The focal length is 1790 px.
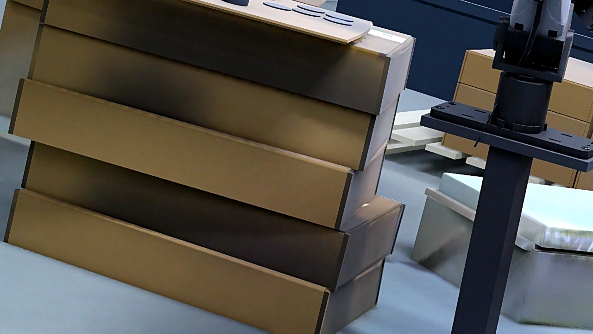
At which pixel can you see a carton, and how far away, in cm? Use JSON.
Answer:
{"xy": [255, 169], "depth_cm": 237.6}

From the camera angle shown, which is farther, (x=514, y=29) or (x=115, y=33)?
(x=115, y=33)

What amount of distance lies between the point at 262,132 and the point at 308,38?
14.2cm

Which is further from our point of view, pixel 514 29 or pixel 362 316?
pixel 362 316

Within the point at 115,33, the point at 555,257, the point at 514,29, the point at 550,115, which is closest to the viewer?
the point at 514,29

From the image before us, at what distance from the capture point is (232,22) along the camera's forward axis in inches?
92.86

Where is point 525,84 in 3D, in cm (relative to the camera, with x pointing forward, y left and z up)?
(206.1, -26.3, 9.5)

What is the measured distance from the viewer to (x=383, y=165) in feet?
12.420

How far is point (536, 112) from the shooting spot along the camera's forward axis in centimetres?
207.3

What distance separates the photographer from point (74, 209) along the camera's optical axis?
2469mm

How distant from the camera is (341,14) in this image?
2544 millimetres

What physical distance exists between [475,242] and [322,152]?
32.3cm

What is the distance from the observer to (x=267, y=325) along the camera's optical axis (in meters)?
2.400

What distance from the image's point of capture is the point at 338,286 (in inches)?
94.37

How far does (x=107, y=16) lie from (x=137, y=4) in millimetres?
44

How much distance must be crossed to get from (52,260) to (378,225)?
18.02 inches

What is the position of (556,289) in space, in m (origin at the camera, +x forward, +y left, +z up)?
(2.800, -0.406, -0.192)

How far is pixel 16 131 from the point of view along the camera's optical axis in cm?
243.8
